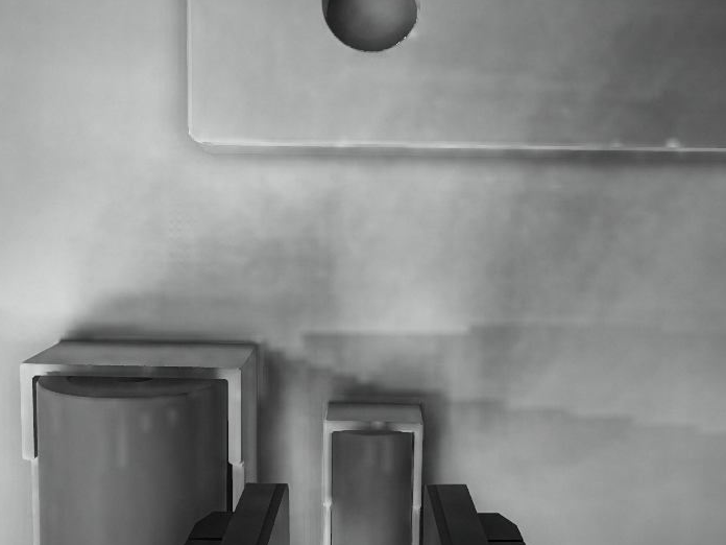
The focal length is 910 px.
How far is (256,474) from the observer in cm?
17.8

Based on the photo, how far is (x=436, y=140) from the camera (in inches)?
6.26

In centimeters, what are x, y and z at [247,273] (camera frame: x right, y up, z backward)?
(-2.2, 0.0, -17.5)

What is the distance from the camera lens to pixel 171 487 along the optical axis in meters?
0.150

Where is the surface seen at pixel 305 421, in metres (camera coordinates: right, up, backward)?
(-0.011, -0.029, -0.178)

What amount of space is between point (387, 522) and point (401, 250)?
5.1 cm

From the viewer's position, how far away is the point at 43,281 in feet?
0.579

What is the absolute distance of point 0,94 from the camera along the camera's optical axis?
173mm

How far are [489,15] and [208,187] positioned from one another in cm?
6.1

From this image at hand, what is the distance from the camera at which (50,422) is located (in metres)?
0.149

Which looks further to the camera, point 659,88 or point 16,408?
point 16,408

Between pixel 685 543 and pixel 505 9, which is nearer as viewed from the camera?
pixel 505 9

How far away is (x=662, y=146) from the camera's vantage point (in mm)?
159

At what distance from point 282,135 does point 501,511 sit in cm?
8.5

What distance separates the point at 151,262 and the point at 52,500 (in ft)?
0.158

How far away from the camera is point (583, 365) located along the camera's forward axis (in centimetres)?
17.6

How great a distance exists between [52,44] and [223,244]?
49 millimetres

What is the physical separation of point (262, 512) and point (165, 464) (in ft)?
0.069

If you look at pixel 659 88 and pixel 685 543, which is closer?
pixel 659 88

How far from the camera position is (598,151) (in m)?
0.171

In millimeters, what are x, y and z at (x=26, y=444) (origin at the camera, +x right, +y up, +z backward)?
(-59, -30, -159)
